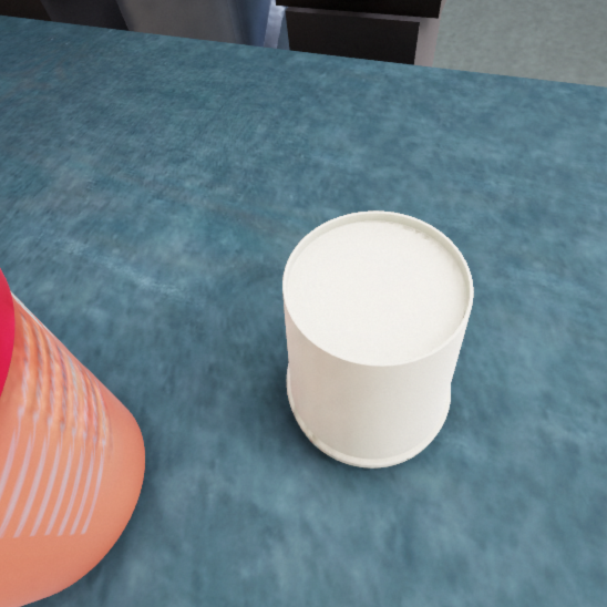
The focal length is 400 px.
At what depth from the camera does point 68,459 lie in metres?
0.12

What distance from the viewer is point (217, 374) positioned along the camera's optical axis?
7.97 inches

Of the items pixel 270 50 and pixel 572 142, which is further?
pixel 270 50

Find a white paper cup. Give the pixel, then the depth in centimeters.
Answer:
(357,306), 11.7 centimeters

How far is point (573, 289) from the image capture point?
0.682 ft

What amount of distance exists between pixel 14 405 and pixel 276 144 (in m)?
0.24

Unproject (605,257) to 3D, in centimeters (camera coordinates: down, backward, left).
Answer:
(-2.5, -21.6, -16.2)

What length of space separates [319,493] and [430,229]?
117 mm

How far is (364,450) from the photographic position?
0.16 meters

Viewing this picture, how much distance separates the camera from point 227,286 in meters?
0.23

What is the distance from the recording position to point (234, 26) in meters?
0.51

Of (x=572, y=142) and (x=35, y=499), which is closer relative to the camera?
(x=35, y=499)

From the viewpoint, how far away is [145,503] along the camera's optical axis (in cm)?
17.6

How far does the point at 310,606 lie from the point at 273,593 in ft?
0.05

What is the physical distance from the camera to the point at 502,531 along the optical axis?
159mm

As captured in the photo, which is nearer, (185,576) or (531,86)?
(185,576)

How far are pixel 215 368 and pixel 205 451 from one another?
0.130 ft

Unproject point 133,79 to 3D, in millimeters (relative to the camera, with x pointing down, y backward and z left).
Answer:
(-206, -357, 157)
